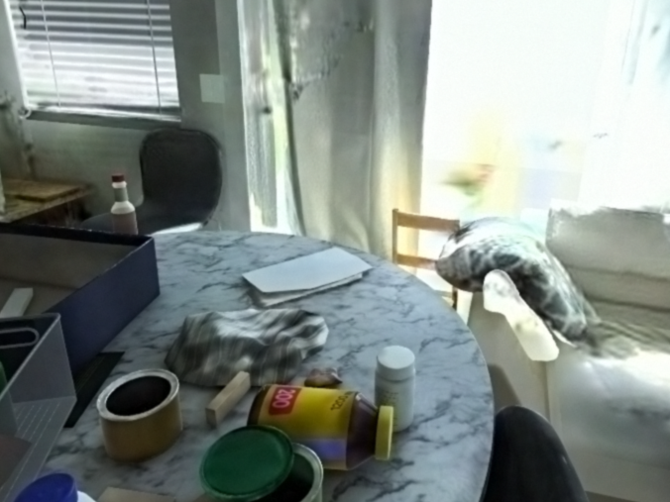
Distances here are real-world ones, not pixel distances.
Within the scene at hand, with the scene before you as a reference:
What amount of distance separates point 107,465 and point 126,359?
202 mm

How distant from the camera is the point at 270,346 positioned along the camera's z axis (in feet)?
2.493

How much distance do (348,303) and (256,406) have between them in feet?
1.217

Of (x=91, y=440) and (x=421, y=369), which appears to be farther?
(x=421, y=369)

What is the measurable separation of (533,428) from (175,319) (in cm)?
60.6

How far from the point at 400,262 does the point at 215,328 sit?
121.3 cm

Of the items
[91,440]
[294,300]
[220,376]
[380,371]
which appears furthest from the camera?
[294,300]

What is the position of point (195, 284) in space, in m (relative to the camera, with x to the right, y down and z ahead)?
(-0.262, 0.060, 1.003)

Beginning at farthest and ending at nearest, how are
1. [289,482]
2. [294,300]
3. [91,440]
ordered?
1. [294,300]
2. [91,440]
3. [289,482]

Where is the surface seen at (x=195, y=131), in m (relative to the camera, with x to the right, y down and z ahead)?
(-0.591, -0.535, 2.172)

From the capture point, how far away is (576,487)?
0.476 metres

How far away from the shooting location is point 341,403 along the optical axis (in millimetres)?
564

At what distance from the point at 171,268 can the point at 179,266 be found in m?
0.016

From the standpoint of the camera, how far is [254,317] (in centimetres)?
85.3

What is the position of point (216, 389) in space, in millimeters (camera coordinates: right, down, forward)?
(-155, 187, 720)

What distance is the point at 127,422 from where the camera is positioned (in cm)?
58.9

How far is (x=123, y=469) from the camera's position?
60.6 centimetres

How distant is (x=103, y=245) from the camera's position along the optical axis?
0.935 metres

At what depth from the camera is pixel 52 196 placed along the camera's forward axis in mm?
2352

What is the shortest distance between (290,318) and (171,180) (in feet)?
5.385

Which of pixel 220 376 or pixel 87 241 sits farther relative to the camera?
pixel 87 241

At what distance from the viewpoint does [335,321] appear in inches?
34.07

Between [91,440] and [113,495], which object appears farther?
[91,440]
